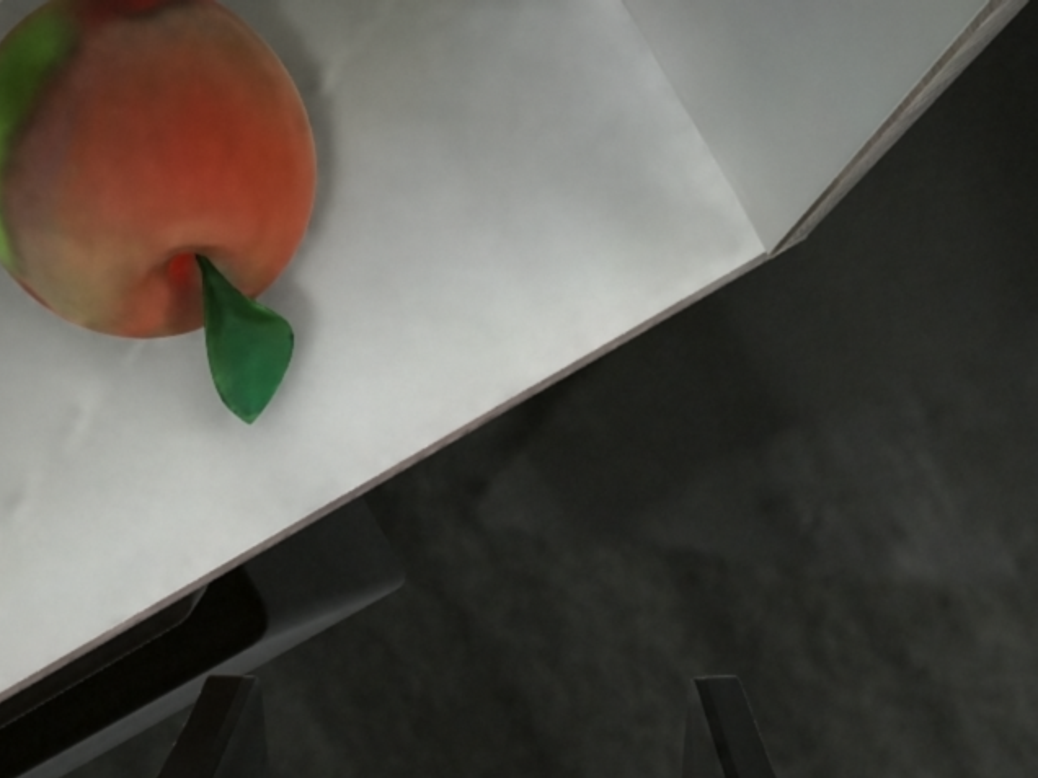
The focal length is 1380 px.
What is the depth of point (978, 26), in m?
0.185
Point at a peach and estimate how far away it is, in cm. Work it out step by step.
Location: (183, 124)
Edge pixels: (75, 324), (247, 22)
Apparent size = √((247 − 75)² + (324 − 22)²) = 348 px
Actual size ≈ 7.5 cm
Depth = focal length × actual size / apparent size = 1380 × 7.5 / 348 = 29.7 cm
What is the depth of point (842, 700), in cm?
84.8
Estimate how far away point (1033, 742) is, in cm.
84.7
